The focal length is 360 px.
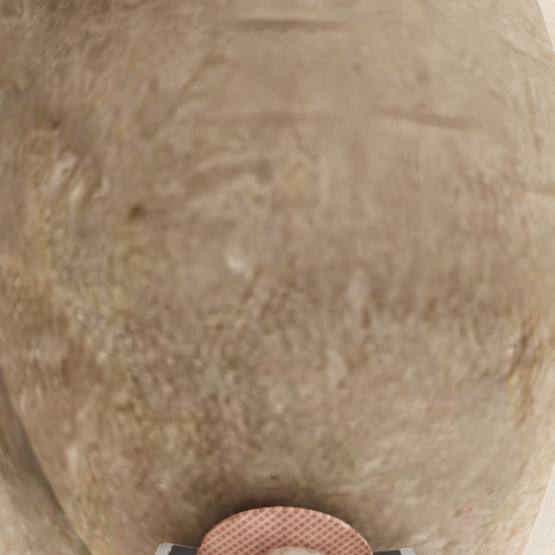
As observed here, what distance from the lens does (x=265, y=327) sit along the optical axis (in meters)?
0.112

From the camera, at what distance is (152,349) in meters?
0.114

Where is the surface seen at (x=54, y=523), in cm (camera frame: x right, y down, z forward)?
(-10.8, 11.0, 11.7)

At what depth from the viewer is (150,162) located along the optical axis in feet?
0.372

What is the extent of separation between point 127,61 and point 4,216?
7.8 cm

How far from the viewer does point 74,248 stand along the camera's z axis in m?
0.115

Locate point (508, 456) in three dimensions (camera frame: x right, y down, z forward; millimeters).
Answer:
(90, 69, 107)

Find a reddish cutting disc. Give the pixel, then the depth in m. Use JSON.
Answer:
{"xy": [224, 550], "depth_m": 0.095}

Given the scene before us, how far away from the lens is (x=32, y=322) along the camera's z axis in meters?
0.116

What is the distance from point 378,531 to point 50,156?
0.193 m

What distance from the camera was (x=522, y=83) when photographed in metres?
0.107

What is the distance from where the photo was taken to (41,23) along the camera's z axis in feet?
0.378

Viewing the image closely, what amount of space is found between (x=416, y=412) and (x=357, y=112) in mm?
104

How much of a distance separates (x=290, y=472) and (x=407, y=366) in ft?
0.178

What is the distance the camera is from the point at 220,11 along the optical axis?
112 mm
